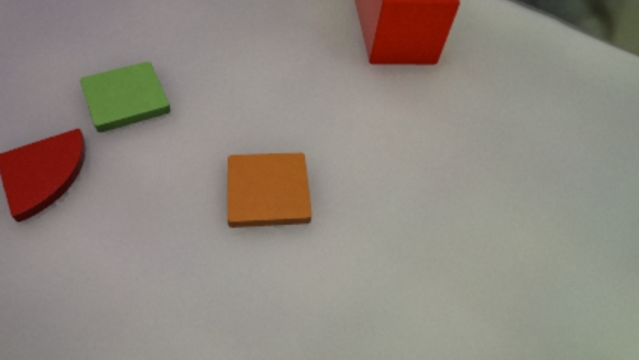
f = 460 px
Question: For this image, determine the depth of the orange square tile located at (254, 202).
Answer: About 0.139 m

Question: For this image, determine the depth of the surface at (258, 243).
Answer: About 0.136 m

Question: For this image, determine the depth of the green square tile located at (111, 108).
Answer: About 0.155 m

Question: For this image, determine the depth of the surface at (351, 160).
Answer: About 0.157 m

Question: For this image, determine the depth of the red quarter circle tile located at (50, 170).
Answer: About 0.139 m

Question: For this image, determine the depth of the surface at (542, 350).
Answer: About 0.125 m

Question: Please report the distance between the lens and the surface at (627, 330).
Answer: About 0.131 m

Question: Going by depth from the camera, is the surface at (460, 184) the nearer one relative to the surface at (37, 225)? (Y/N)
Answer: N

